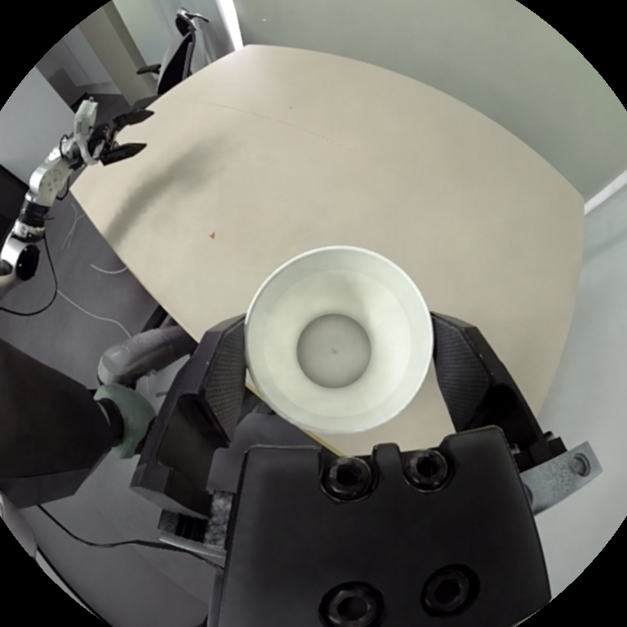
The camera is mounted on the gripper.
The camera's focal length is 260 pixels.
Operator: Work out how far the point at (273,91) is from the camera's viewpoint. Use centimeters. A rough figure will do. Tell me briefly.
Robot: Along the camera's viewing axis, the point at (273,91) is 44 cm out.
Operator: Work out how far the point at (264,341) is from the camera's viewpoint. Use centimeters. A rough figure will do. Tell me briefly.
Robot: Along the camera's viewing axis, the point at (264,341) is 11 cm out.
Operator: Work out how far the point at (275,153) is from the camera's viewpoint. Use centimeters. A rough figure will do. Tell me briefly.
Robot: Along the camera's viewing axis, the point at (275,153) is 39 cm out.
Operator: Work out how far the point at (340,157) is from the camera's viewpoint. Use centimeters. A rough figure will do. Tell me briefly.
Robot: Along the camera's viewing axis, the point at (340,157) is 38 cm out.
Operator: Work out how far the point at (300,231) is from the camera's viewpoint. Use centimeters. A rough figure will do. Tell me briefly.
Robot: Along the camera's viewing axis, the point at (300,231) is 35 cm out.
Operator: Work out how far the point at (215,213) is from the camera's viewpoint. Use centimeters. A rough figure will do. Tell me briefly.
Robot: Along the camera's viewing axis, the point at (215,213) is 36 cm out.
